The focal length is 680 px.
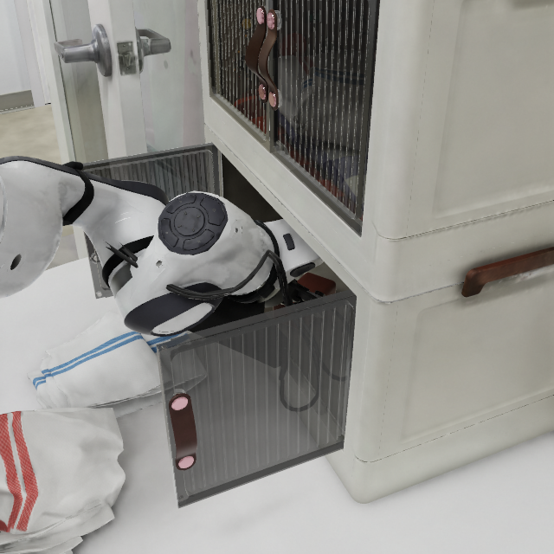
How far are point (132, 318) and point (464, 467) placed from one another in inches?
16.11

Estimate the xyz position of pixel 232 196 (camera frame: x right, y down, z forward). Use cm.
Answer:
(-6.6, -11.9, 100.7)

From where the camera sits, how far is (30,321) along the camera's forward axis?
0.994m

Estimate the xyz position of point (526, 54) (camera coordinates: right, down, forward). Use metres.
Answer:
(0.187, -0.167, 0.508)

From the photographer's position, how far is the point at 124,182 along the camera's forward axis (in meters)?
0.751

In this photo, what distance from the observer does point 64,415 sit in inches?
26.71

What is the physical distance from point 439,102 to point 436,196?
81 mm

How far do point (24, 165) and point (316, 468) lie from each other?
0.448 m

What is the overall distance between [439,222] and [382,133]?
9.4 cm

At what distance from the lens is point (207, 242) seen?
2.177 ft

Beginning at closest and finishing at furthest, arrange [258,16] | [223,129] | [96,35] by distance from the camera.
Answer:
[258,16] → [223,129] → [96,35]

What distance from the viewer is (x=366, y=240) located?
576mm

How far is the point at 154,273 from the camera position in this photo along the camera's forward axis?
69.4 centimetres

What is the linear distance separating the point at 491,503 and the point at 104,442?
418 millimetres

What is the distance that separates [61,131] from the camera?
2002 mm

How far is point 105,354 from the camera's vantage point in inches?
34.06

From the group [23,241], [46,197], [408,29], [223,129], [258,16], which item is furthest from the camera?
[223,129]

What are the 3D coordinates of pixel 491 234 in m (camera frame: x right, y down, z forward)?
(0.187, -0.037, 0.592)

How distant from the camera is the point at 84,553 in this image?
2.230 feet

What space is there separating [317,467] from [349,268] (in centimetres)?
27.2

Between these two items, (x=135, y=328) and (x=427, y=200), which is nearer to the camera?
(x=427, y=200)

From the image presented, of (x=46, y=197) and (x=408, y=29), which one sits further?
(x=46, y=197)
